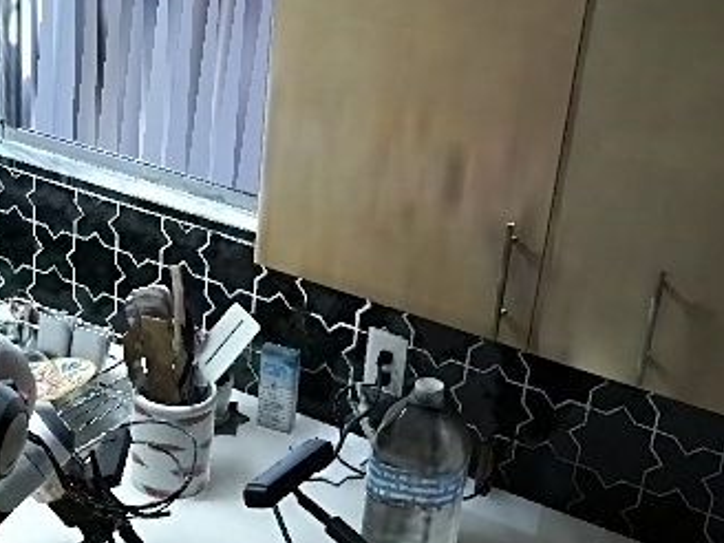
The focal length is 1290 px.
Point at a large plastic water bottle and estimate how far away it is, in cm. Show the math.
Pixel: (405, 524)
Edges: (366, 476), (463, 491)
Span in the image = √((463 − 366)² + (491 − 476)²) = 98 px
Actual span ≈ 14.8 cm
Depth = focal length × actual span ÷ span in the image = 1290 × 14.8 ÷ 98 = 194.8 cm
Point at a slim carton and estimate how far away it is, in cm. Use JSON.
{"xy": [272, 356], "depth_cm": 229.2}
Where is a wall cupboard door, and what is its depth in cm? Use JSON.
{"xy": [455, 54], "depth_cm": 168.3}
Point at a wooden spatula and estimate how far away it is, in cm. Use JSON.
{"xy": [157, 358], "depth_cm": 209.6}
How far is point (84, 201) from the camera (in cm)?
254.3
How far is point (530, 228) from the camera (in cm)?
169.9
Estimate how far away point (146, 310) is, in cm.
212.8
